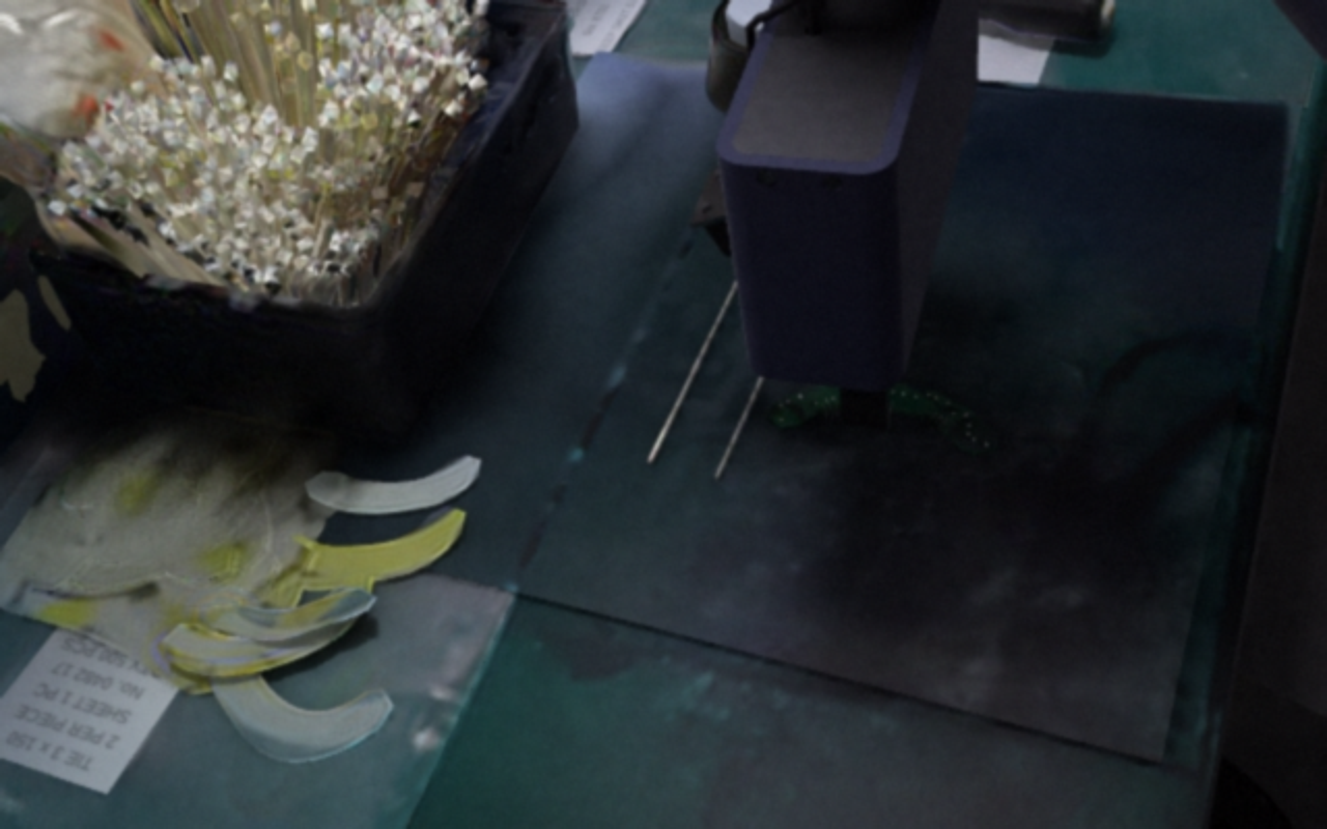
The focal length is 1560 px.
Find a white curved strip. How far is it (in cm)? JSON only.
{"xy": [341, 492], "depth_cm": 57.3}
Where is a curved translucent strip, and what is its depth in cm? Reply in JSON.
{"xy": [235, 651], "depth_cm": 53.0}
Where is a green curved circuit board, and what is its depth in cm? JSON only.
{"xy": [983, 436], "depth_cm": 54.6}
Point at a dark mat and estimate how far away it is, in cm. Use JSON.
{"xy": [944, 583], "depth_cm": 51.4}
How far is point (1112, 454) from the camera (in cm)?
53.8
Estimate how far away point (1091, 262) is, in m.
0.597
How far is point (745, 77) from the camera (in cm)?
41.7
